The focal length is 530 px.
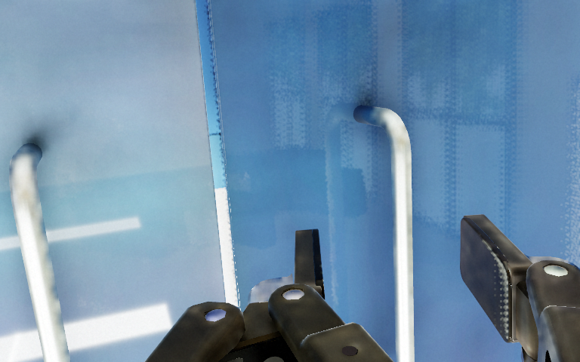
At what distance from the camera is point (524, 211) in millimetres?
223

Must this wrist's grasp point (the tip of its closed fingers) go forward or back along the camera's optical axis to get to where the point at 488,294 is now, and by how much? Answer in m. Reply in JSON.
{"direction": "back", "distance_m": 0.023}

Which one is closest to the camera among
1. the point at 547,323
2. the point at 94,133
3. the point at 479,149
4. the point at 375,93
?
the point at 547,323

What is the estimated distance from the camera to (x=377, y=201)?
0.197m

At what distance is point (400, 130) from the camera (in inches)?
6.46

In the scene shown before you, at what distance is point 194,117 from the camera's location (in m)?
0.167

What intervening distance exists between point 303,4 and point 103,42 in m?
0.064

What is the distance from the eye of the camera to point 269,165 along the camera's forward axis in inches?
7.08

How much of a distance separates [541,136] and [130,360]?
179 mm

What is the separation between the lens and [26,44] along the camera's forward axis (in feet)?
0.482

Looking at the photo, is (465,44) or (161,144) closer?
(161,144)

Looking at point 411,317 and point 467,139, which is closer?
point 411,317

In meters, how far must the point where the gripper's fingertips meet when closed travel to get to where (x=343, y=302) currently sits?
0.041

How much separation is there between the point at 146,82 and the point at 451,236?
130 mm

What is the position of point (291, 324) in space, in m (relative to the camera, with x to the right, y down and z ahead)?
(0.000, 0.030, 0.110)

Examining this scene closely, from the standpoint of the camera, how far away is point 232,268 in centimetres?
18.7

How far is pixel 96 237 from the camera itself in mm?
163

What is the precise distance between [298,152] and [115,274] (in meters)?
0.071

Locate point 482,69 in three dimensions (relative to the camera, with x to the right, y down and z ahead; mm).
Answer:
(73, -43, 202)

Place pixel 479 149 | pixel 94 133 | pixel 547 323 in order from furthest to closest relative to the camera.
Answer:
pixel 479 149 → pixel 94 133 → pixel 547 323

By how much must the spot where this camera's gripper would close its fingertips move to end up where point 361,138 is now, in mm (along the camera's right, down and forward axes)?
(-6, -37, 20)

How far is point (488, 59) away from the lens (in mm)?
202

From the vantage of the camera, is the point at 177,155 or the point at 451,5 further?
the point at 451,5

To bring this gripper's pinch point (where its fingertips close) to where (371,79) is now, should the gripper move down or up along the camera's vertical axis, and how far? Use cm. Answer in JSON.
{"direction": "up", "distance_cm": 5.7}

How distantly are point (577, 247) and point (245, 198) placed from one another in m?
0.156

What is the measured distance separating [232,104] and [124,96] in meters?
0.033

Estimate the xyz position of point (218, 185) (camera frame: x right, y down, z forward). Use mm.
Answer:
(-25, 2, 188)
